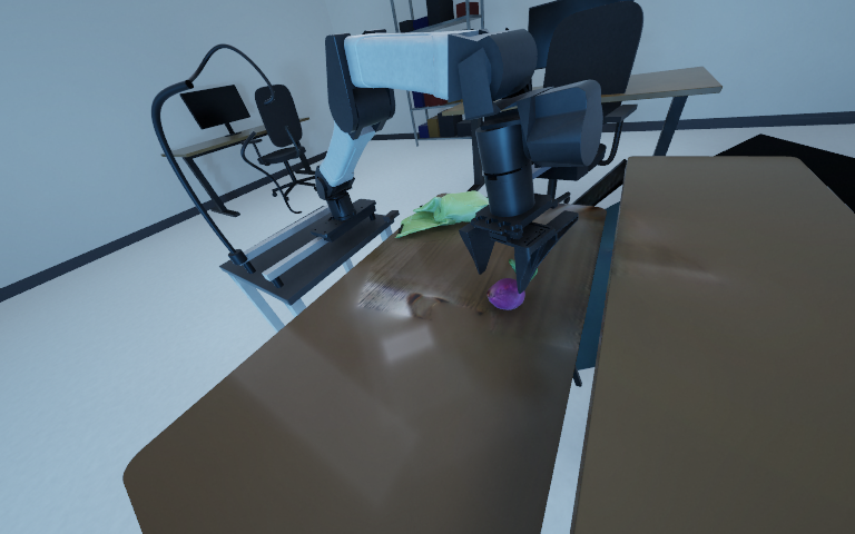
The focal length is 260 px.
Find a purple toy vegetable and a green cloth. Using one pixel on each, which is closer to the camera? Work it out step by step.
Purple toy vegetable: at (502, 288), depth: about 37.7 cm
Green cloth: at (441, 215), depth: about 63.3 cm
Comparison: 37.7 < 63.3
Answer: purple toy vegetable
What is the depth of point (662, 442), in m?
0.17
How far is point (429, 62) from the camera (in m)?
0.28
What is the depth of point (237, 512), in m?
0.26
